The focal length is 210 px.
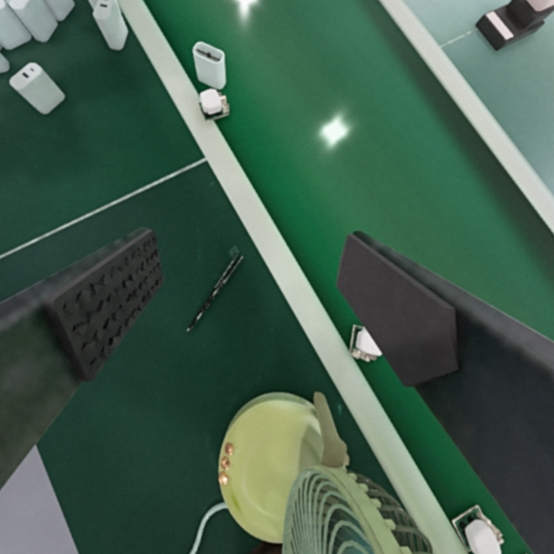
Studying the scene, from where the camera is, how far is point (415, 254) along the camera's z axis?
14.49 inches

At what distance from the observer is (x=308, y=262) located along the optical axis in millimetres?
333

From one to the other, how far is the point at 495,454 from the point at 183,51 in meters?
0.542

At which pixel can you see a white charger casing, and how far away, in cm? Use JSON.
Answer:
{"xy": [47, 91], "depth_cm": 25.4}

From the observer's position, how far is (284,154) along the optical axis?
0.341m

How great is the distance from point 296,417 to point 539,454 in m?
0.270

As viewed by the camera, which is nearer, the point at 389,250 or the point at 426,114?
the point at 389,250

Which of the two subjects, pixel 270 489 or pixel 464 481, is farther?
pixel 464 481

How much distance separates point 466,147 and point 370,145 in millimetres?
169

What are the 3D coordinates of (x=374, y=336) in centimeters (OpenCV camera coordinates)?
(2.8, 1.7, 7.3)

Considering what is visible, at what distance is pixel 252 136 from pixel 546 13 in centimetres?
56.9

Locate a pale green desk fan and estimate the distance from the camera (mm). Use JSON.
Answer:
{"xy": [277, 446], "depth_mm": 262}

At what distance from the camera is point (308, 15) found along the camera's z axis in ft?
1.231

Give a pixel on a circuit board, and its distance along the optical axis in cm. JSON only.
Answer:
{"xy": [209, 103], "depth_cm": 29.9}

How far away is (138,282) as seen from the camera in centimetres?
6.8

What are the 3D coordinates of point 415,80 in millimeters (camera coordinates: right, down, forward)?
(235, -353, 402)

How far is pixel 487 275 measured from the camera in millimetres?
388

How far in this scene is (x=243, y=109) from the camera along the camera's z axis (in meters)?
0.334

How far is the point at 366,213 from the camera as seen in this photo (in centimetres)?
35.9

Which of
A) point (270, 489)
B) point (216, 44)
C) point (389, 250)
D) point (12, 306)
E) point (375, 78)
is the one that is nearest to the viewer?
point (12, 306)
